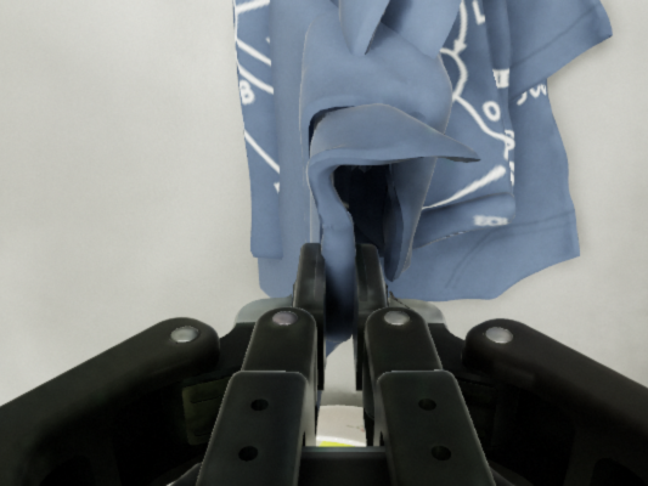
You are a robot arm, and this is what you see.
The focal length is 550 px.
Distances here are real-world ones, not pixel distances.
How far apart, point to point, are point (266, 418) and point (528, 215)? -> roughly 250 mm
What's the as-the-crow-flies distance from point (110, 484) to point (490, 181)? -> roughly 213 mm
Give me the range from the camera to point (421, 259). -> roughly 317 mm
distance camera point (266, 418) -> roughly 75 mm
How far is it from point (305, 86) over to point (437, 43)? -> roughly 48 mm
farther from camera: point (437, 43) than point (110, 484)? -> yes
